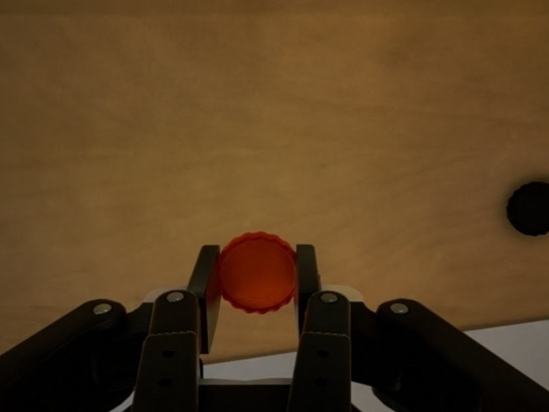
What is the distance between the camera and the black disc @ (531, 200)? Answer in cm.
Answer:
I'd say 26.2 cm.
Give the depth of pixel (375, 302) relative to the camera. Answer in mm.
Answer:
Close to 288 mm.
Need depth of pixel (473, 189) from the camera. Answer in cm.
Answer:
About 26.5 cm from the camera.
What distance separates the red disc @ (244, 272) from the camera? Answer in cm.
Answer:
17.3 cm from the camera.
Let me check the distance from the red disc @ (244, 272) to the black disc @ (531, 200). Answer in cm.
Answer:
Somewhere around 18.1 cm.
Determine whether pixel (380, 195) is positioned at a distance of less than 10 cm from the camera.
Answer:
No.
